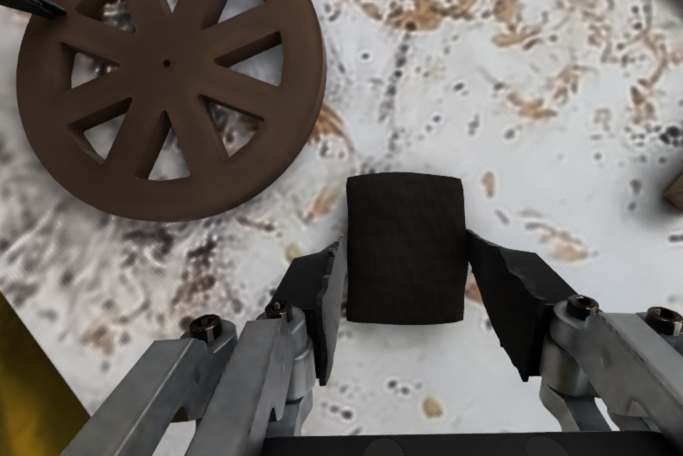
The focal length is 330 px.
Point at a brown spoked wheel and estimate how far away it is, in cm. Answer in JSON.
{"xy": [165, 94], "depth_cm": 13.6}
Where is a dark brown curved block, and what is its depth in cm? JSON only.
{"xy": [426, 248], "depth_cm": 12.3}
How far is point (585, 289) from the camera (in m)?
0.130
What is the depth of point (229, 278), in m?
0.135
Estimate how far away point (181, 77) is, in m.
0.136
